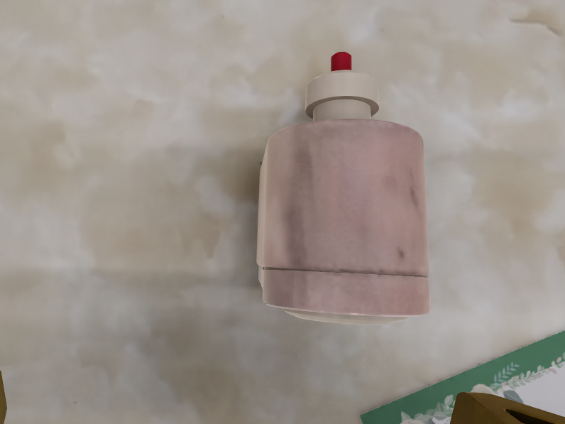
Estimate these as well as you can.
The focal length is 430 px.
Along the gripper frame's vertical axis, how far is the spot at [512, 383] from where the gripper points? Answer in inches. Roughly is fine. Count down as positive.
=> 3
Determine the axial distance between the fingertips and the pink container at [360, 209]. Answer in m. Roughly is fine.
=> 0.05
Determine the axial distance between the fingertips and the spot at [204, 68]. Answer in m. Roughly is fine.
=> 0.17
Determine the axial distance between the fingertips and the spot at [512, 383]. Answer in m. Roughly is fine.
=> 0.09
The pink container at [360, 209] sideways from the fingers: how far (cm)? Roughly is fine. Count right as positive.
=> 4
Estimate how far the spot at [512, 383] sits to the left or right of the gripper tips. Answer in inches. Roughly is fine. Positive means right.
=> 5
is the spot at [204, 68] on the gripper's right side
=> nope
